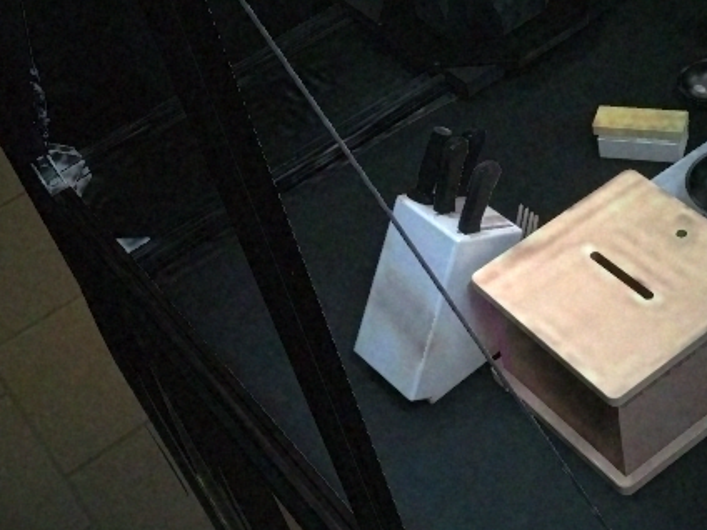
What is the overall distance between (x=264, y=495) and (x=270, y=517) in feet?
0.142

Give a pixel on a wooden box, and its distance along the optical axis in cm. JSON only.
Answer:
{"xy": [589, 297], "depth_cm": 83.6}

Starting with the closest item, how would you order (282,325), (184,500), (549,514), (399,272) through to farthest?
(282,325), (549,514), (399,272), (184,500)

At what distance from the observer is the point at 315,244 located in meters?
1.096

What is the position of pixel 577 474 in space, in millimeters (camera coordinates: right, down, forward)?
(154, 144, 876)

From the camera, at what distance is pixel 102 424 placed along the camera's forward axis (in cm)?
204.4

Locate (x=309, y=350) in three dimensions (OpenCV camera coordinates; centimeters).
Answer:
(-2.1, 4.2, 62.3)

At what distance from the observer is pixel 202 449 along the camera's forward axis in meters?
1.442

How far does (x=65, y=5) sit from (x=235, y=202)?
0.674 meters

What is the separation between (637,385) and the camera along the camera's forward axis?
0.781 metres

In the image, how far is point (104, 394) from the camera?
2.088 m

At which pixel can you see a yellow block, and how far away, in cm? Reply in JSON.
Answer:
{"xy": [662, 127], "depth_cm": 104.8}

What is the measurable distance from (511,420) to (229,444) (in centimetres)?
60.5

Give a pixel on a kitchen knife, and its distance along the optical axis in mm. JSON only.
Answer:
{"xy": [449, 190], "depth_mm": 889}

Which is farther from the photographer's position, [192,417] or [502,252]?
[192,417]

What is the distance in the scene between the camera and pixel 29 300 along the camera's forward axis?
2287 mm

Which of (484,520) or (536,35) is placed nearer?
(484,520)

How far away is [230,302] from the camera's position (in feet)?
3.512

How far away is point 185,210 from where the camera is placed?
116.8cm

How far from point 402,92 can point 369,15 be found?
0.118 meters
